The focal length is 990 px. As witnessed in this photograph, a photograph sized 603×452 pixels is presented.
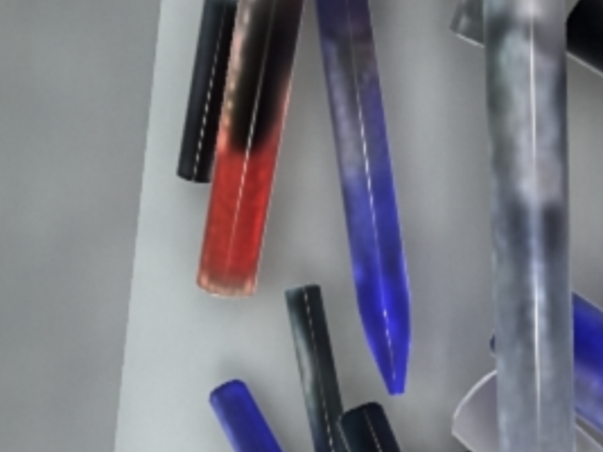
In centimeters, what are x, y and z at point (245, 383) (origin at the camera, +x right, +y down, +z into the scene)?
(-1.2, 3.4, 21.5)

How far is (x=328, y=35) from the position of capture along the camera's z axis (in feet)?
0.601

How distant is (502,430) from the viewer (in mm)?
146

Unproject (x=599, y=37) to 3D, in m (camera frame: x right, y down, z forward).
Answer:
(0.045, -0.029, 0.150)

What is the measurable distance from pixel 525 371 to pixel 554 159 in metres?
0.031

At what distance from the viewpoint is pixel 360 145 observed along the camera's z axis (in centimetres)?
18.2

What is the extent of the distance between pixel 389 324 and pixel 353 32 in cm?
5.3

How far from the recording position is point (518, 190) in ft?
0.463

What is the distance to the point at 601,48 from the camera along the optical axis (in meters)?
0.150

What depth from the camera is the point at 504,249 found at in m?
0.143

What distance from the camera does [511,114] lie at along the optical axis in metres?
0.141

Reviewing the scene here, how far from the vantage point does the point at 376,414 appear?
0.616ft

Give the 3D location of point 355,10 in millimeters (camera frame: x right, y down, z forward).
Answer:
(10, -38, 182)

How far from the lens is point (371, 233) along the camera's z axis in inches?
7.15
